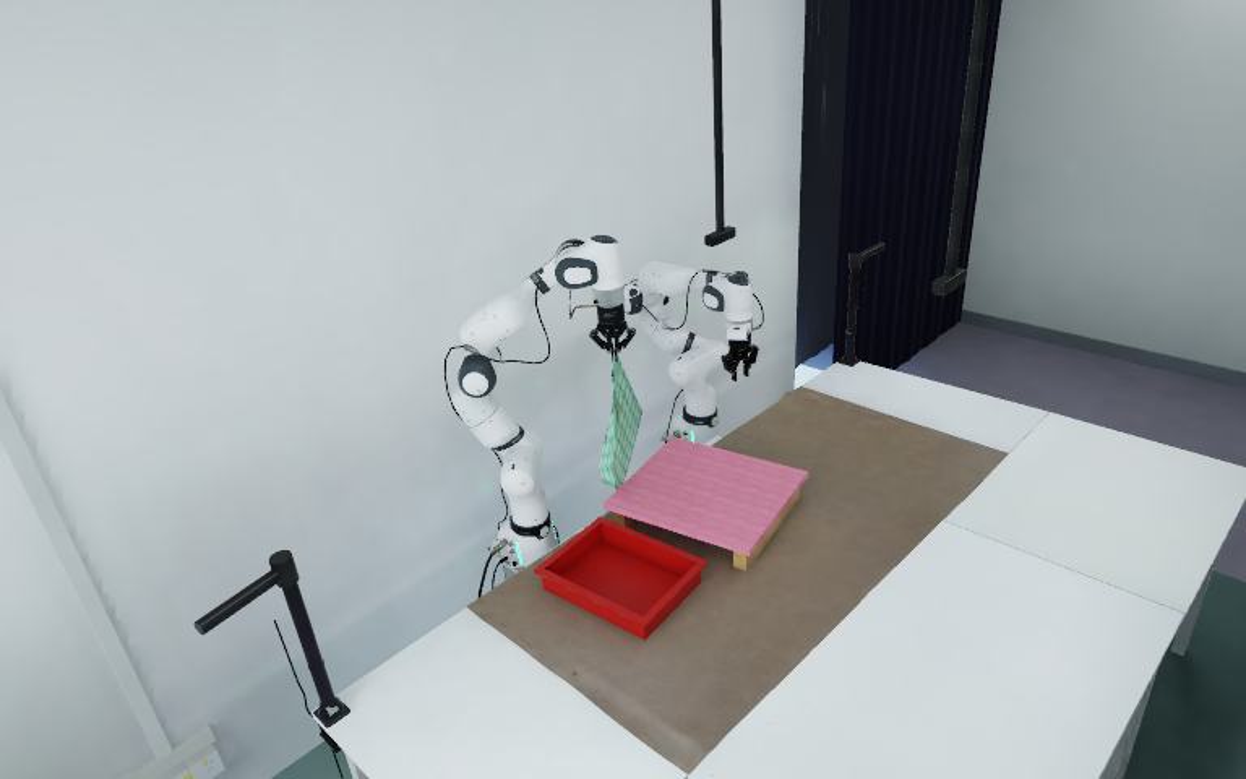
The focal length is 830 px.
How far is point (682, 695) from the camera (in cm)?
196.6
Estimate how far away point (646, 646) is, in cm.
211.1
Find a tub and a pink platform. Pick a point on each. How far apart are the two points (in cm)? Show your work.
Tub: pixel (599, 565), depth ≈ 239.6 cm
Pink platform: pixel (716, 507), depth ≈ 245.3 cm
Difference in the image plane ≈ 37.8 cm
Depth difference = 245.3 − 239.6 = 5.7 cm
Total distance = √(difference in the image plane² + depth difference²) = √(37.8² + 5.7²) = 38.2 cm
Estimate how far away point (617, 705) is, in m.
1.95
